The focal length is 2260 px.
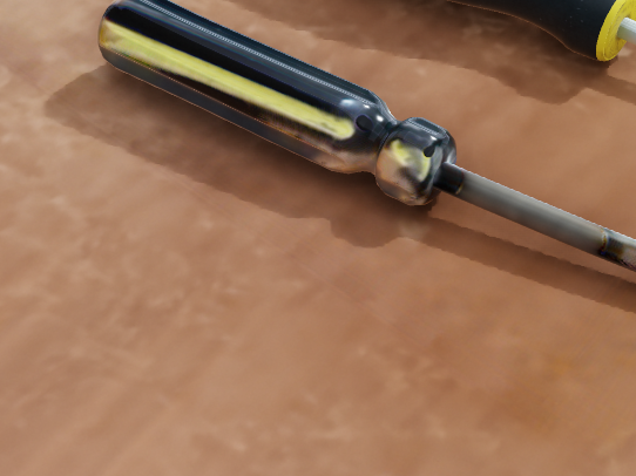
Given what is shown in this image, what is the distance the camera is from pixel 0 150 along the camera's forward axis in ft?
1.51

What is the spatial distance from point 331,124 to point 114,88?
5.5 centimetres

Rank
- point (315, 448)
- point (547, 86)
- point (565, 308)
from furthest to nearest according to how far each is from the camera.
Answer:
point (547, 86) → point (565, 308) → point (315, 448)

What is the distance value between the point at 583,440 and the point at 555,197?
0.217 feet

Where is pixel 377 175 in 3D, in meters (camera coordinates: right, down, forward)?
(0.012, -0.012, 0.444)

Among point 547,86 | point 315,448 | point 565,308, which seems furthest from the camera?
point 547,86

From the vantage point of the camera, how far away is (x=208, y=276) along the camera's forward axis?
1.422 feet

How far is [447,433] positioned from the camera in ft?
1.32

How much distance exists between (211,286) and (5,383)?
4.5cm

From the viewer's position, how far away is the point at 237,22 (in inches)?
19.46

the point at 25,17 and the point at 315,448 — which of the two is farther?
the point at 25,17

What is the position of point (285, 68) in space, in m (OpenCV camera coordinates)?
(-0.006, -0.034, 0.453)

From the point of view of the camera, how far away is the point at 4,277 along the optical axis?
17.03 inches

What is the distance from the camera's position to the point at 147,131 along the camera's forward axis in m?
0.47

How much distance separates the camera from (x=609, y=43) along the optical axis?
0.48 metres

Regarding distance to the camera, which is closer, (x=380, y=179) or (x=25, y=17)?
(x=380, y=179)

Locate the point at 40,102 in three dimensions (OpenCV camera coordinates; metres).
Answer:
(-0.058, -0.028, 0.473)

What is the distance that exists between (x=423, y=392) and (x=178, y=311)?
0.164 feet

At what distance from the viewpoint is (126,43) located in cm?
46.5

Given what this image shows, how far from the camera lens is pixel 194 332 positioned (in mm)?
422

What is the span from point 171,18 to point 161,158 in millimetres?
29

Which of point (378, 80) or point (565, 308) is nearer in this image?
point (565, 308)

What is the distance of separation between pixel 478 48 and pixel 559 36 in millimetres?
18
